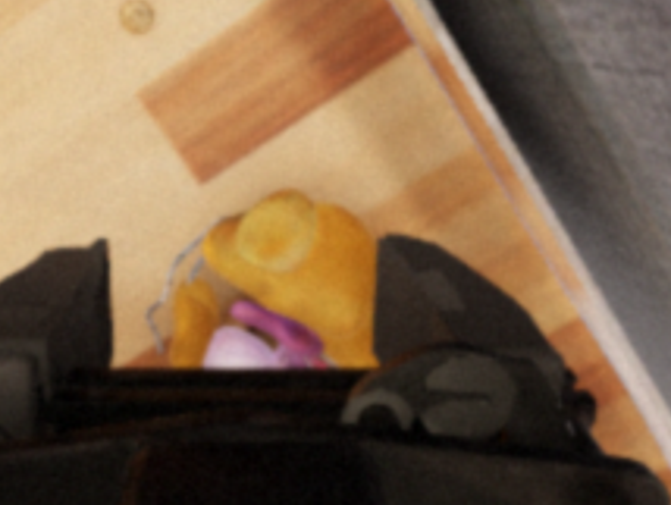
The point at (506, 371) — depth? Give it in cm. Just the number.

10.4

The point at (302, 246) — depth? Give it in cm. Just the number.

18.6

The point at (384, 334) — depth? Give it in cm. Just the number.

14.9

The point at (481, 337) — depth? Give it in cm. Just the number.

11.3

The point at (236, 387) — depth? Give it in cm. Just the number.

11.9

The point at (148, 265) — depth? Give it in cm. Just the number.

20.9

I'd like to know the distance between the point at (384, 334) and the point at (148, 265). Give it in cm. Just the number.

8.5

